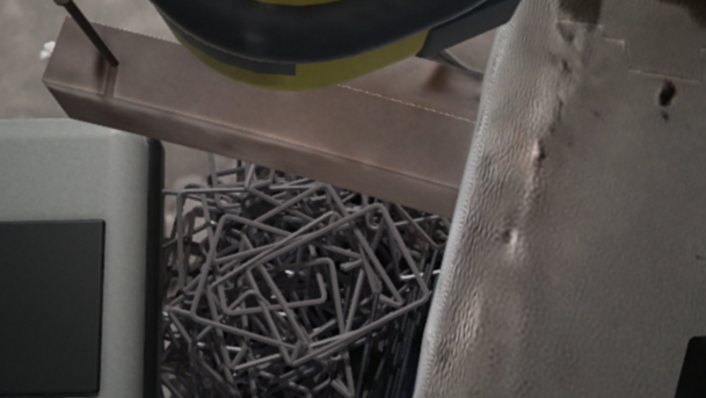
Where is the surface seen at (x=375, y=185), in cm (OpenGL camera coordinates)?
(0.9, 0.6, -36.3)

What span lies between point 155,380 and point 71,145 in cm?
30.6

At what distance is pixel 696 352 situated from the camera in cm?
11.1

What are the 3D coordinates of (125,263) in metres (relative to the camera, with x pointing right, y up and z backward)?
(-0.267, -0.076, -1.043)

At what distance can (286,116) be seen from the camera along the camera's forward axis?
0.34 meters

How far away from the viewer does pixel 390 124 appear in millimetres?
342

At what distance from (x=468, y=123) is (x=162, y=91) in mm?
118

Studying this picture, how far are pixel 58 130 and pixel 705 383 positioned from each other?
3.435 ft

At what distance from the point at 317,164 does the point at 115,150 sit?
762 millimetres

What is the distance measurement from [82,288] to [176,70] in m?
0.73

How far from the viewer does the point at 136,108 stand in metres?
0.34

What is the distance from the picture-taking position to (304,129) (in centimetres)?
34.0

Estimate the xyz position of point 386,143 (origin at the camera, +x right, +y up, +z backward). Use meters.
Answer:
(0.013, 0.021, -0.340)

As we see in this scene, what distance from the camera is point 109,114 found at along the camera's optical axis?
1.192ft

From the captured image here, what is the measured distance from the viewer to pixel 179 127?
0.36 meters

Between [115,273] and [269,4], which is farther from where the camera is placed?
[115,273]

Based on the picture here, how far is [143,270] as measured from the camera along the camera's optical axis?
1070 millimetres

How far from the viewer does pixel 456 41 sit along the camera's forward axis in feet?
0.51

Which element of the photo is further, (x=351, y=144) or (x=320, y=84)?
(x=351, y=144)

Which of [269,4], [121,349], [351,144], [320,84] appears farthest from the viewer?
[121,349]

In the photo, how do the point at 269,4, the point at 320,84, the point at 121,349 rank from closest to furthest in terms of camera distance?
the point at 269,4 < the point at 320,84 < the point at 121,349

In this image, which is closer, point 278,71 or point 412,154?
point 278,71
